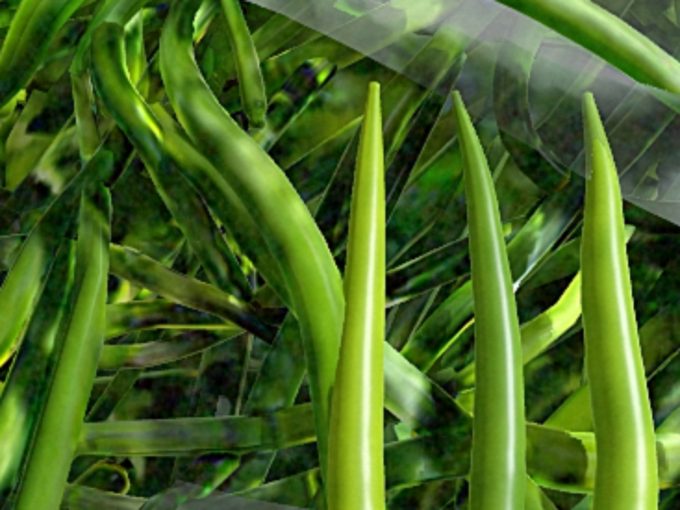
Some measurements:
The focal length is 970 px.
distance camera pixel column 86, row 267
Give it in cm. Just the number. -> 21.7
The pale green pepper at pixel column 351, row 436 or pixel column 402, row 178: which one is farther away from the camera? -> pixel column 402, row 178
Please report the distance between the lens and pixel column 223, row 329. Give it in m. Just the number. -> 0.235
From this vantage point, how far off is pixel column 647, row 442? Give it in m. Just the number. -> 0.192
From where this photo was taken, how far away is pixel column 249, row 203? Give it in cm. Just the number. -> 20.7
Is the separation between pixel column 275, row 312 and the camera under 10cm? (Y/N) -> N.
